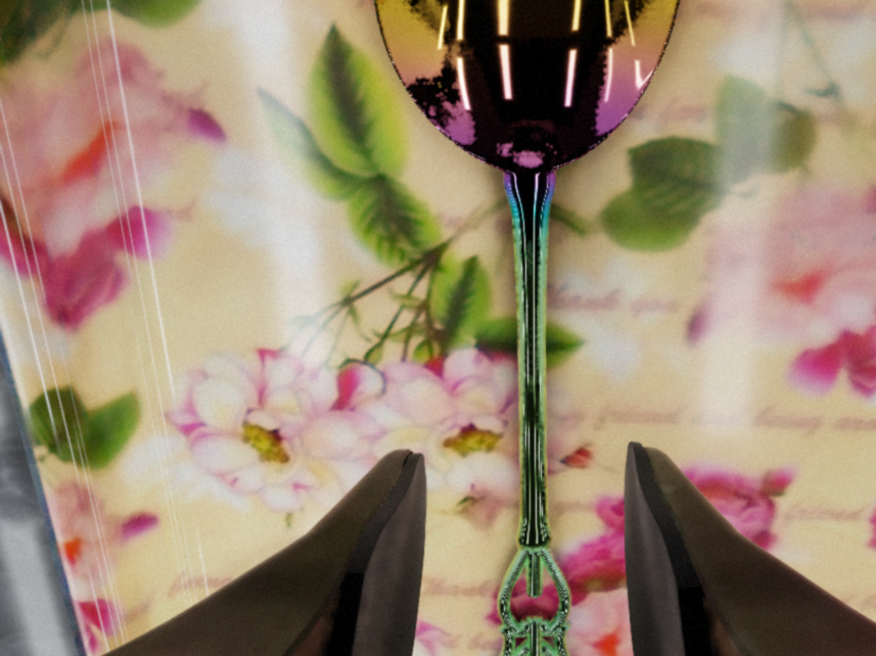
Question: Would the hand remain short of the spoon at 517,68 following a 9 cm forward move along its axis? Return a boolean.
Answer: false

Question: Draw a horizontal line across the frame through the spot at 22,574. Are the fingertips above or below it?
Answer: above

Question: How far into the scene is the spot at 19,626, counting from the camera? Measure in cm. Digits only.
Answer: 23

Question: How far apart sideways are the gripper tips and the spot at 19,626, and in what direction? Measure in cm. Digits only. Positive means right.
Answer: -11

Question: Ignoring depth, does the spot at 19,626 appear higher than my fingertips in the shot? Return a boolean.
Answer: false

